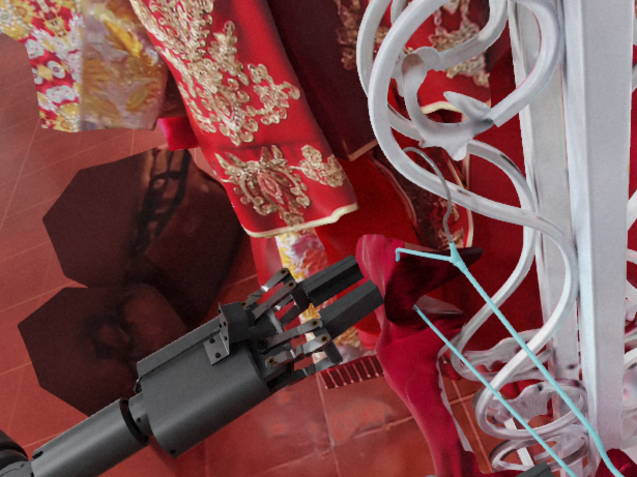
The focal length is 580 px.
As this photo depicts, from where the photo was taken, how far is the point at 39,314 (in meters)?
1.799

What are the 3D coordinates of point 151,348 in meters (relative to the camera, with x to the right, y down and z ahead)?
(-0.535, 0.352, 1.886)

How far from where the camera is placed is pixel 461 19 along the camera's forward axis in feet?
1.587

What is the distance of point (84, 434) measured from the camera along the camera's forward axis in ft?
1.574

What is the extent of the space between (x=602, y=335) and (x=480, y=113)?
235 millimetres

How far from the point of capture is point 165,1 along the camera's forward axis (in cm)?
51.7

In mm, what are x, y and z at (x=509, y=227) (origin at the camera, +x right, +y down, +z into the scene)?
(220, -13, 672)

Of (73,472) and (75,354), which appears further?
(75,354)

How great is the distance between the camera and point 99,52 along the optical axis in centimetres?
59.9

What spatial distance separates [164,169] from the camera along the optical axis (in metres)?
2.244

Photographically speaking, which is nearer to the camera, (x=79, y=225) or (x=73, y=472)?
(x=73, y=472)

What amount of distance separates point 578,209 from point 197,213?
1982mm

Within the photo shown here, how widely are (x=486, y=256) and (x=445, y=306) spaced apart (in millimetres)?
157

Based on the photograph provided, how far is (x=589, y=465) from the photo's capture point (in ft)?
2.182

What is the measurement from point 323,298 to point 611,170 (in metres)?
0.273

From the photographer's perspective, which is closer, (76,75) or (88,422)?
(88,422)

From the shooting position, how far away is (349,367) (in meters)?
0.972
